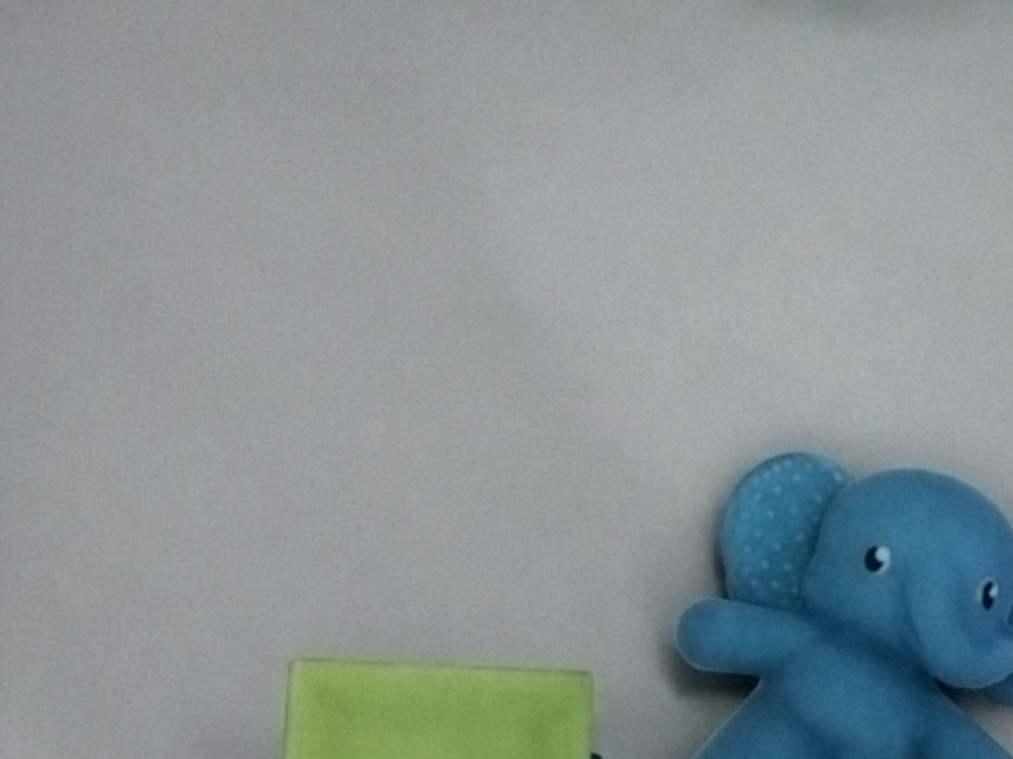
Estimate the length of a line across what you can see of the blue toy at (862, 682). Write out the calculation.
Actual span: about 6.6 cm
Edge pixels: (688, 605), (997, 743)
Span in pixels = sqrt((997 - 688)^2 + (743 - 605)^2) = 338 px
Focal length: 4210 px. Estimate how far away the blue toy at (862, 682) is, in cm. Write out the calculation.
Depth = focal length * actual span / span in pixels = 4210 * 6.6 / 338 = 82.2 cm
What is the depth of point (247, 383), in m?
0.862
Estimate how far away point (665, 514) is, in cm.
86.0
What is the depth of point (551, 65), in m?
0.883
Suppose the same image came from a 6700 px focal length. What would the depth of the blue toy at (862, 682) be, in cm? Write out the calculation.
Depth = focal length * actual span / span in pixels = 6700 * 6.6 / 338 = 130.8 cm
